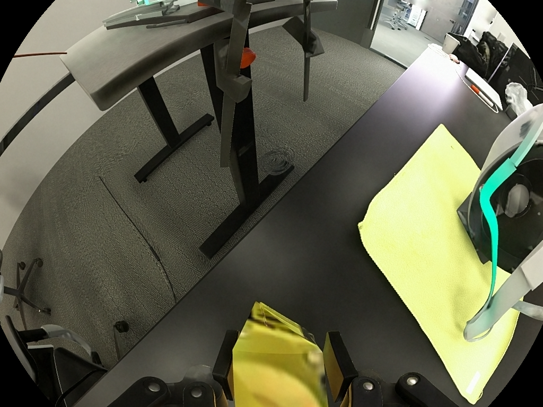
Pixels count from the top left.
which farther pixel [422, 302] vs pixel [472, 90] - pixel [472, 90]
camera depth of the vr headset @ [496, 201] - 0.14 metres
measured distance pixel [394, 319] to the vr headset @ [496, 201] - 0.19 metres
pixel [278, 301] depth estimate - 0.17 metres
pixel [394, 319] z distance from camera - 0.16 metres
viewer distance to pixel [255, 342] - 0.08 metres
